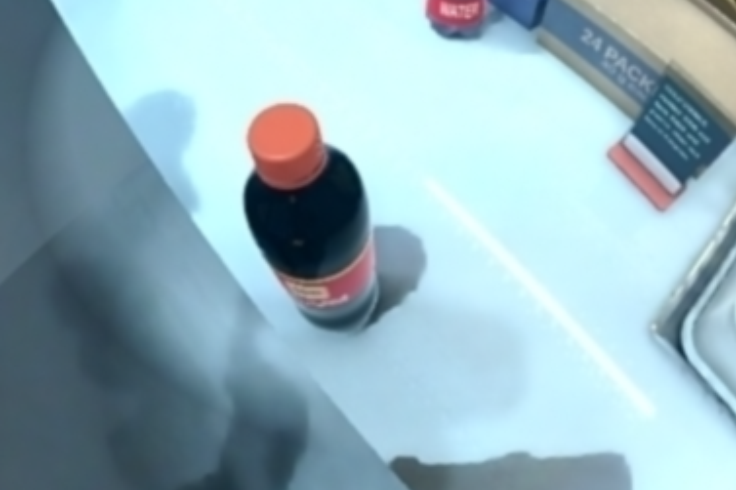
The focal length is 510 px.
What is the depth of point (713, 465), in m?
0.340
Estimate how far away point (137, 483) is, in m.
1.105
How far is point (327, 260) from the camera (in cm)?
24.1
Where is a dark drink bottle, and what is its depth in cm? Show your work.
Pixel: (321, 274)
Edge pixels: (265, 261), (372, 225)
Apparent size = sqrt((372 - 265)^2 + (261 - 225)^2) = 113 px
True size: about 5.8 cm
Depth = focal length * true size / apparent size = 510 * 5.8 / 113 = 26.2 cm
